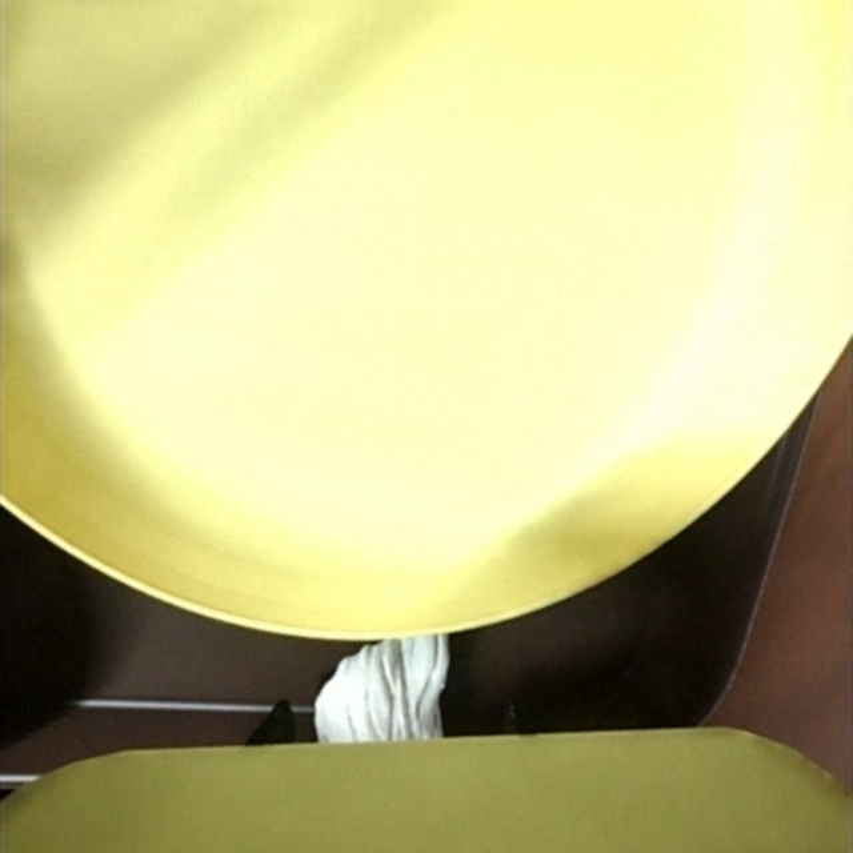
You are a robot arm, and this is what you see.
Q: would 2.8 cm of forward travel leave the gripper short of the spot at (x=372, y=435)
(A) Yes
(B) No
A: (B) No
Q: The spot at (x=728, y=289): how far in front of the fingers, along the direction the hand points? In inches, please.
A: 0.5 in
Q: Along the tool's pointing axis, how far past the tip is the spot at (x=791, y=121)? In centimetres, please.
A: 1.3 cm
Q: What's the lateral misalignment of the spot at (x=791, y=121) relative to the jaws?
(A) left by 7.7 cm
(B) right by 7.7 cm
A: (B) right by 7.7 cm
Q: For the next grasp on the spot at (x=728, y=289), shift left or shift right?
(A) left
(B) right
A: (B) right
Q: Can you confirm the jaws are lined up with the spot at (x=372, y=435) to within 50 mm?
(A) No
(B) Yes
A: (A) No
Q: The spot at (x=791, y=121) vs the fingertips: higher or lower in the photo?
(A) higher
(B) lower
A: (A) higher
